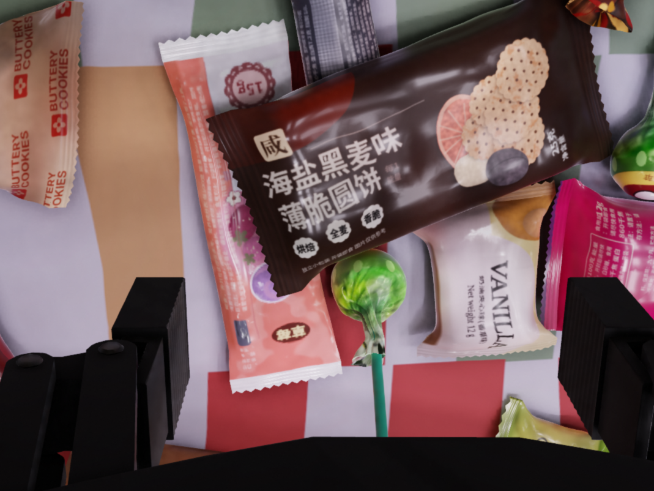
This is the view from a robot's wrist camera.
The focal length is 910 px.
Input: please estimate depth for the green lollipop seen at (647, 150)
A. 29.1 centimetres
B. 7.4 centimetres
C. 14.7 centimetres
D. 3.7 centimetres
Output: A
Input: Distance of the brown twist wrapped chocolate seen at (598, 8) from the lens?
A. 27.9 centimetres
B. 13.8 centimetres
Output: A
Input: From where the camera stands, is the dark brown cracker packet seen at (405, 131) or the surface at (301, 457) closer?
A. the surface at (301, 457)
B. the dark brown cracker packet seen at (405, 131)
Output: A
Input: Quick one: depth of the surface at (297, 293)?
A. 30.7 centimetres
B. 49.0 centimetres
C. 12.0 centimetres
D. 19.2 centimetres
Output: A
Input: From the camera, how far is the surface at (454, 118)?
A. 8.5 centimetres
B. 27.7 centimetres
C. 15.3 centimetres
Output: B
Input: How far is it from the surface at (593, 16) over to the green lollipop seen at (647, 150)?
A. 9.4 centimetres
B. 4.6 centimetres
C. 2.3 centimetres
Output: B
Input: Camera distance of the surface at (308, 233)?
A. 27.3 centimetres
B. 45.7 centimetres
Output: A
